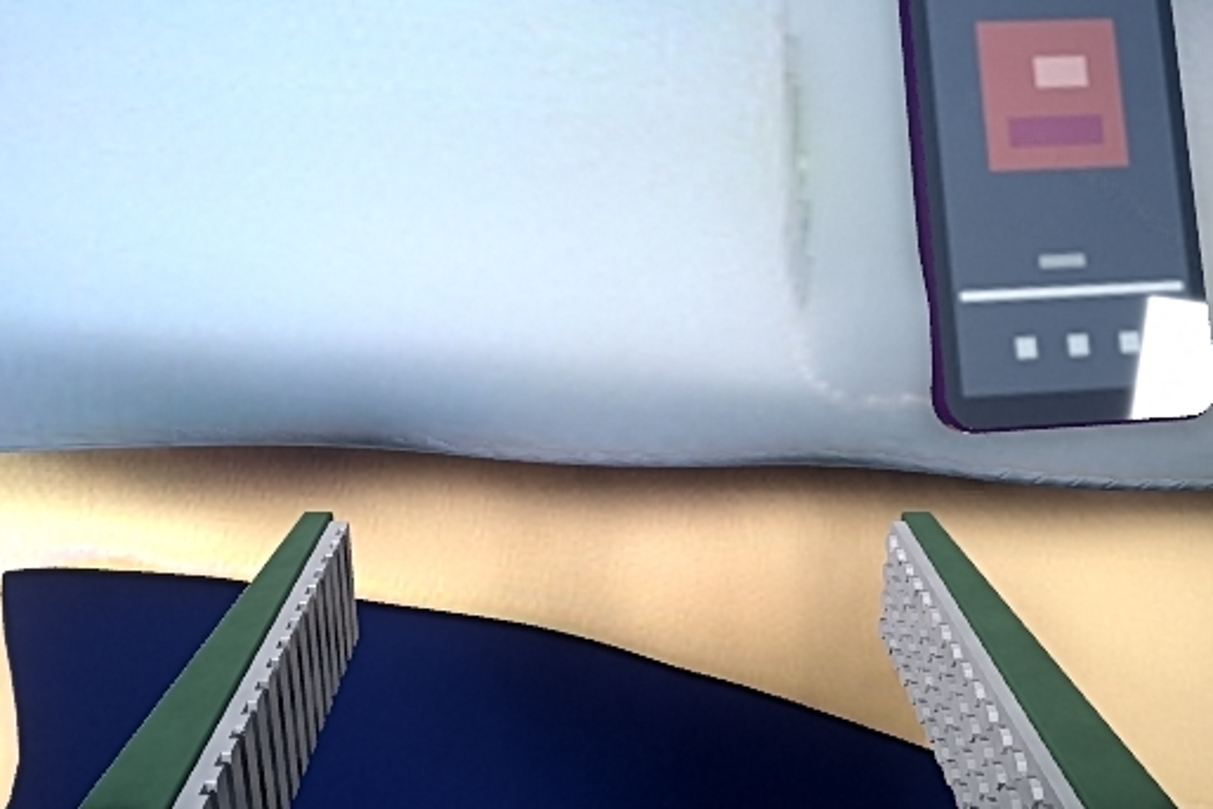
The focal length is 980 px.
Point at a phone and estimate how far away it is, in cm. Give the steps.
Position in the image: (1027, 305)
Edges: (911, 158), (1186, 133)
Apparent size = √((1186 - 911)² + (158 - 133)²) = 276 px
Real size ≈ 7.5 cm
Distance from the camera = focal length × real size / apparent size = 980 × 7.5 / 276 = 26.6 cm
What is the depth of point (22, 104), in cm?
24.9
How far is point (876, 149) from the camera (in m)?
0.259
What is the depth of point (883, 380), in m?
0.253
